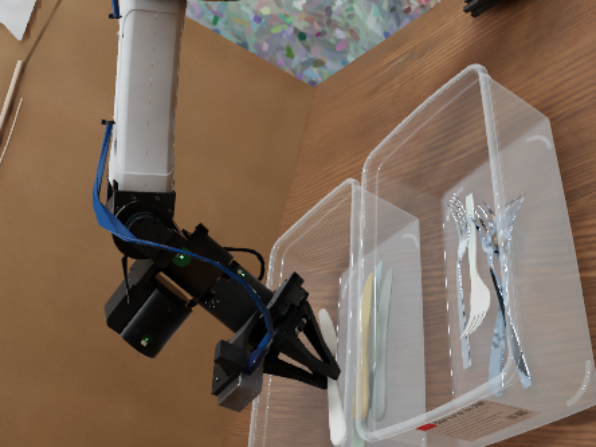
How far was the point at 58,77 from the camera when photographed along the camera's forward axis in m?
1.073

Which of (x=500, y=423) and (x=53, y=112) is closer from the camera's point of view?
(x=500, y=423)

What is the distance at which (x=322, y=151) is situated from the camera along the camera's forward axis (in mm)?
1172

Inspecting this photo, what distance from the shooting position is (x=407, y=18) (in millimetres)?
1448

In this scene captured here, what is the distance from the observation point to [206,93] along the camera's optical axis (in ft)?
3.906

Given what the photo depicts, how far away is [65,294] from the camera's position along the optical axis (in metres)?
1.027

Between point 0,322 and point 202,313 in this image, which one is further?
point 202,313

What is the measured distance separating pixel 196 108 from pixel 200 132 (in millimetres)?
39

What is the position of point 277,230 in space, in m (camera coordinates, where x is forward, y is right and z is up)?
(1.213, -0.033, -0.010)

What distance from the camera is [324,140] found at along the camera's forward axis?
3.879ft

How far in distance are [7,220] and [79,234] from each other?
3.83 inches

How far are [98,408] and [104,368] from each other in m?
0.052

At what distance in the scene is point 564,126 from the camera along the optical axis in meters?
0.711

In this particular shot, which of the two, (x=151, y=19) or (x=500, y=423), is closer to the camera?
(x=500, y=423)

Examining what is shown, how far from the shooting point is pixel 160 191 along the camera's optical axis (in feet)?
2.307

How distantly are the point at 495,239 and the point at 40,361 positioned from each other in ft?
2.018

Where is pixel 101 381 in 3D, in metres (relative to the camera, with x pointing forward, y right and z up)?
(1.032, -0.264, -0.212)

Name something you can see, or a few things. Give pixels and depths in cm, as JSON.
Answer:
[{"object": "clear plastic container", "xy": [551, 320], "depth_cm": 57.1}, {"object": "white fork", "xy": [481, 298], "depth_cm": 72.1}]
